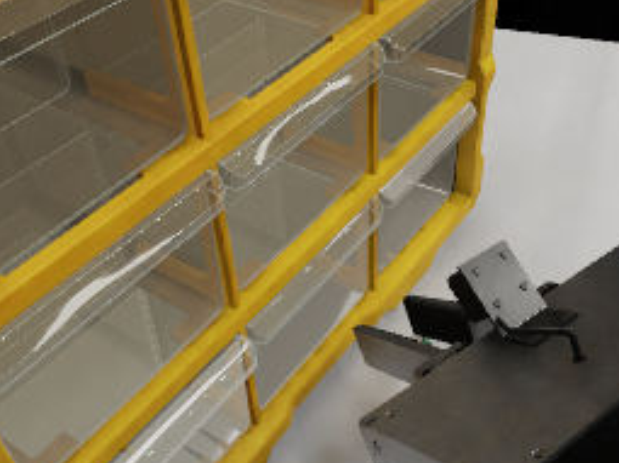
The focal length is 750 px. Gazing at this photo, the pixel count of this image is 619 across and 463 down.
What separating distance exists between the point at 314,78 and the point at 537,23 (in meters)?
1.656

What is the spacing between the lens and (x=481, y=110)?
0.501 m

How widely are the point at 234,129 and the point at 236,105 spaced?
0.049 ft

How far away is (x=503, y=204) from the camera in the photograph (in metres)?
0.578

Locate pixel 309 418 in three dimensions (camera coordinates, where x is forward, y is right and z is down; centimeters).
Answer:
(44.3, 0.0, 11.1)

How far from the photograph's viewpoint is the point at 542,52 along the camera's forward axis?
2.462 feet

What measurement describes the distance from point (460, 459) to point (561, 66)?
0.577 metres

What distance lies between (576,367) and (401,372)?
12.2cm

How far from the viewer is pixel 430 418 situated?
270 mm

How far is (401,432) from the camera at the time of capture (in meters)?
0.268

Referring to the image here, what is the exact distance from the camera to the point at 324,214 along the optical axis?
399 mm

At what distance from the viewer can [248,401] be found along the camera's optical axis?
401 mm

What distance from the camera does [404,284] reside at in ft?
1.633

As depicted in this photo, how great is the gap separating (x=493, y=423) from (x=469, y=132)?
0.986 feet

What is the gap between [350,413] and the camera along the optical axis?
17.48 inches

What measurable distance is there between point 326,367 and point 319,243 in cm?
9.8

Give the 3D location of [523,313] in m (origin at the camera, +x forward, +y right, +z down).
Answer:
(0.311, 0.090, 0.035)

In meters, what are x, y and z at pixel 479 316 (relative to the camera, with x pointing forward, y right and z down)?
(0.315, 0.072, 0.036)
